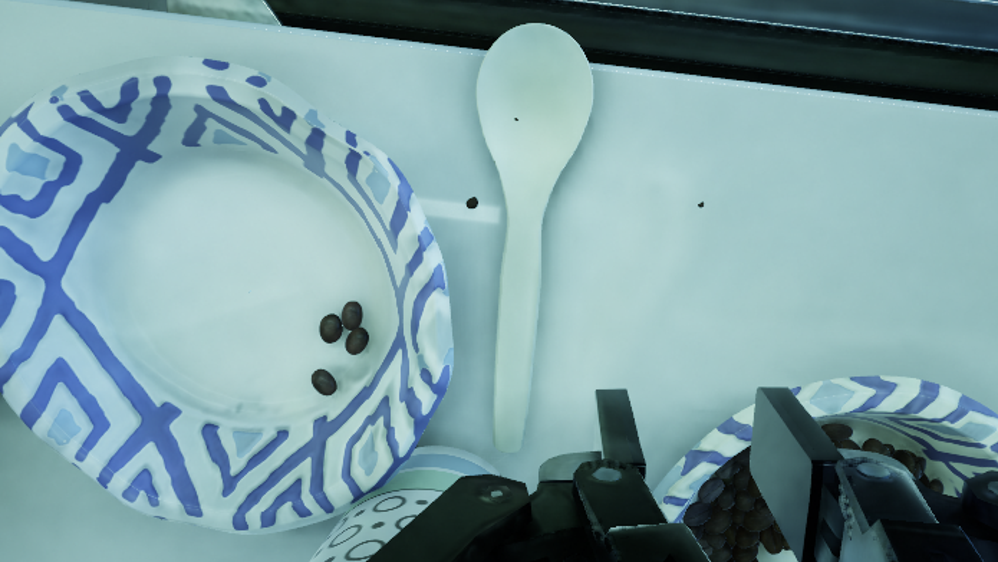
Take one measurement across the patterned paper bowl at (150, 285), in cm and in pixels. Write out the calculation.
Real span ≈ 15.0 cm
Opposite edges: (226, 61), (226, 531)
Span in the image = 531 - 61 = 470 px
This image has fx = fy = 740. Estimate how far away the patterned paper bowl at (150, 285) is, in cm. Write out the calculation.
Depth = focal length · real span / span in the image = 740 · 15.0 / 470 = 23.6 cm
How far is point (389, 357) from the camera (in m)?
0.255
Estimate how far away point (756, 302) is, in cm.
26.5
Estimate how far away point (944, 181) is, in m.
0.252
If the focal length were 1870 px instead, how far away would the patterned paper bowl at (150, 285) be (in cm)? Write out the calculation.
Depth = focal length · real span / span in the image = 1870 · 15.0 / 470 = 59.7 cm
